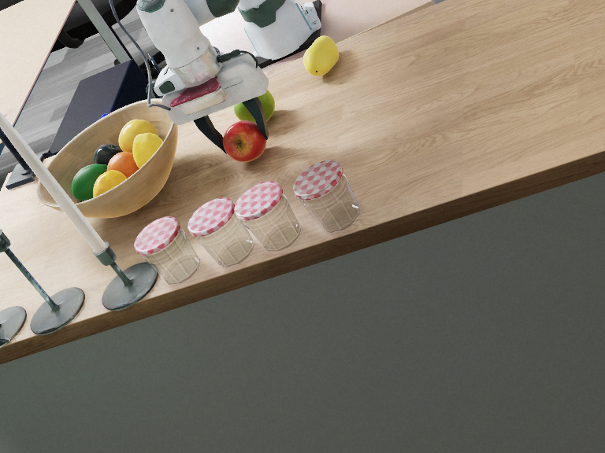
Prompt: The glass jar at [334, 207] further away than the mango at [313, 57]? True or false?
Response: false

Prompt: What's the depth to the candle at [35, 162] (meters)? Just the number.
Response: 2.06

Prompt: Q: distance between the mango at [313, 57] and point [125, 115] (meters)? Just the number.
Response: 0.41

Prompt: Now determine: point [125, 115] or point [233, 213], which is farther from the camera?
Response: point [125, 115]

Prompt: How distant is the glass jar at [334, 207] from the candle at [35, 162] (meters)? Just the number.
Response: 0.50

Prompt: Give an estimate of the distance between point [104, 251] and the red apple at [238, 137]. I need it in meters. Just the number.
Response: 0.34

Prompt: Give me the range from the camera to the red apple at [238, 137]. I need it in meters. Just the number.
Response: 2.32

